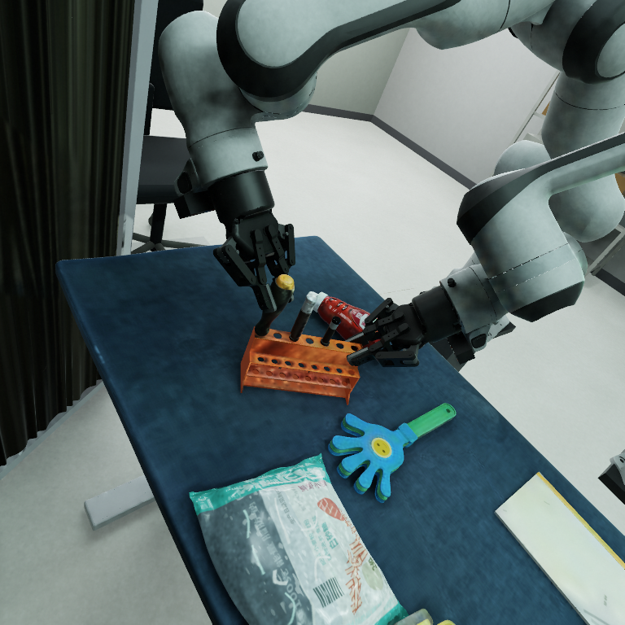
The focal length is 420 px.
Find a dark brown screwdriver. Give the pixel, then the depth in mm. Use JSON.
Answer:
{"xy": [280, 292], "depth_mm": 537}

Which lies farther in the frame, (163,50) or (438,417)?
(438,417)

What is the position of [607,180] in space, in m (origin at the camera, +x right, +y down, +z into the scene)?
(0.494, -0.221, 0.699)

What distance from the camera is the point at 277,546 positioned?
0.43 m

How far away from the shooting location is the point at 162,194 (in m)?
1.45

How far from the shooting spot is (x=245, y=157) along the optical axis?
486 mm

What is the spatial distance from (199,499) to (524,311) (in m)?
0.43

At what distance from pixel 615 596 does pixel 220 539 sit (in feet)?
1.83

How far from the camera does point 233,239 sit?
0.51m

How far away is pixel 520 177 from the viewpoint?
47.5cm

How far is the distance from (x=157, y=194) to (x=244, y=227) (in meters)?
1.07

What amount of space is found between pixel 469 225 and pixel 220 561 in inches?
18.46

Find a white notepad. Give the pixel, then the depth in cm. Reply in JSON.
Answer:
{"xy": [584, 583], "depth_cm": 57.8}

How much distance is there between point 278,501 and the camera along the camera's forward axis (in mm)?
463

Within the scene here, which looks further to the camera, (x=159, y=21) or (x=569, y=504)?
(x=159, y=21)

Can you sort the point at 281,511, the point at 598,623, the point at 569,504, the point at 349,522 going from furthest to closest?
the point at 569,504 → the point at 598,623 → the point at 349,522 → the point at 281,511

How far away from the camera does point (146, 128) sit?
1684 millimetres

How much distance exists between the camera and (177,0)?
1476 millimetres

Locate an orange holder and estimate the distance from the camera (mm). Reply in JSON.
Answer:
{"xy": [248, 377], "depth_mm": 645}

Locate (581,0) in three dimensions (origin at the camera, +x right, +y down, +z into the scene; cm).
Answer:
(30.9, -35.9, 48.0)
